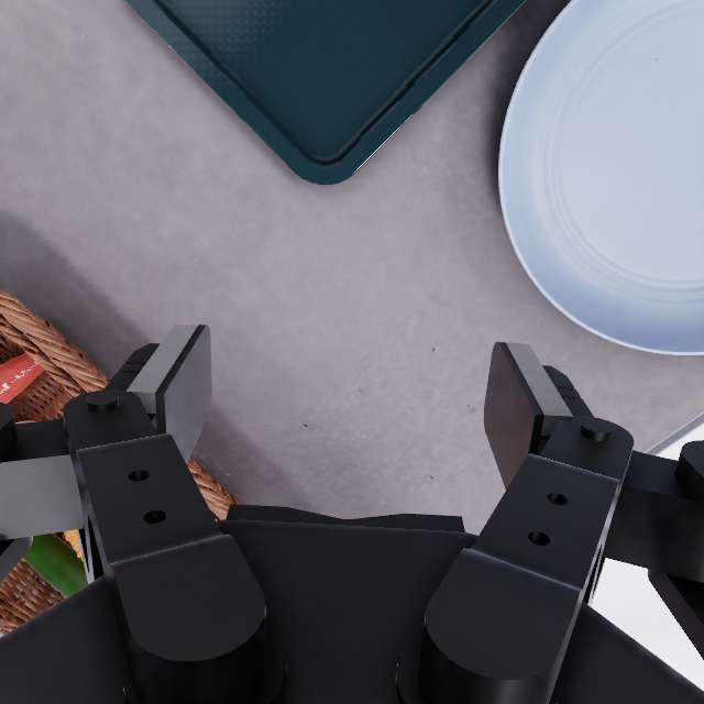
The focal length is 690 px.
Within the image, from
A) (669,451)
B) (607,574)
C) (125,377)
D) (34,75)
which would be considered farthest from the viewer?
(607,574)

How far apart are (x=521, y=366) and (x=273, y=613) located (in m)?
0.081

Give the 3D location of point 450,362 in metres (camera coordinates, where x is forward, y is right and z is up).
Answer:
(0.409, 0.058, -0.006)

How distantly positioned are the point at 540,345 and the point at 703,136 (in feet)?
0.439

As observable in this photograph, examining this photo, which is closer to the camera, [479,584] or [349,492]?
[479,584]

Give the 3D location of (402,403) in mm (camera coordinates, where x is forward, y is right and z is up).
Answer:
(424, 31, -31)

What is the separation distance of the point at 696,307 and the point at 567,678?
347mm

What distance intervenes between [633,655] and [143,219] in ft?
1.237

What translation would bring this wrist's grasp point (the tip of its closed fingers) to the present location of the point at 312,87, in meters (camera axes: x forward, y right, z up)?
(0.201, -0.020, 0.141)

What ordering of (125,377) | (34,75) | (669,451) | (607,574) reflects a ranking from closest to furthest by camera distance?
(125,377), (34,75), (669,451), (607,574)

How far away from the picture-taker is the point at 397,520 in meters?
0.091

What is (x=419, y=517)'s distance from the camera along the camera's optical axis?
9.2cm

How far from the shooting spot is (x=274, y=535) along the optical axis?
3.36 inches

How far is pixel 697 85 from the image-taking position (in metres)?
0.332

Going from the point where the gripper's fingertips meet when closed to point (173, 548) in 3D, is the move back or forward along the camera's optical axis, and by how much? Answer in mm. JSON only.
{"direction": "back", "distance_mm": 85}

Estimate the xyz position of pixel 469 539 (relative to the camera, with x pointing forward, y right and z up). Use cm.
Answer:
(8.7, 1.5, -2.4)

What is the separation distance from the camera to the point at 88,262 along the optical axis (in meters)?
0.415

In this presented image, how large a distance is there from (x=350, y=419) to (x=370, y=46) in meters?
0.213

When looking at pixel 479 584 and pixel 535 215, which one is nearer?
pixel 479 584

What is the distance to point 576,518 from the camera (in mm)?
82

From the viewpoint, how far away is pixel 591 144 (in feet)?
1.143

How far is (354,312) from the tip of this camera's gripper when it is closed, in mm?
250

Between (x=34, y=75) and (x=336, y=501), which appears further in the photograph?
(x=336, y=501)

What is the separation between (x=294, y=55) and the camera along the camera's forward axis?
35.3 cm

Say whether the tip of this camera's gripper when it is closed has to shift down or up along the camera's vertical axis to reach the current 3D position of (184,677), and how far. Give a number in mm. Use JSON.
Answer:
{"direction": "down", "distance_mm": 22}

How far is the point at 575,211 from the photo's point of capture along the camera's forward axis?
0.362 meters

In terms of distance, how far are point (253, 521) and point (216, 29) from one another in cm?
32.9
